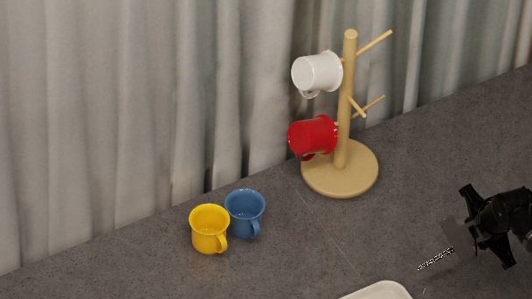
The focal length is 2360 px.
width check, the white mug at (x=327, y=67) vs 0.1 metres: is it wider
No.

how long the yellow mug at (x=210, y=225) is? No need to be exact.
0.1 metres.

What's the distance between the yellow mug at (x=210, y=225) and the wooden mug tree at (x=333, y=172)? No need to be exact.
0.3 metres.

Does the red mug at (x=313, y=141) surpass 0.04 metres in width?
Yes.

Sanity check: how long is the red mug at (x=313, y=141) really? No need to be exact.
0.1 metres.

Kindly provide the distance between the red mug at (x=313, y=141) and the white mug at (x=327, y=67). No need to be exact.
0.2 metres.

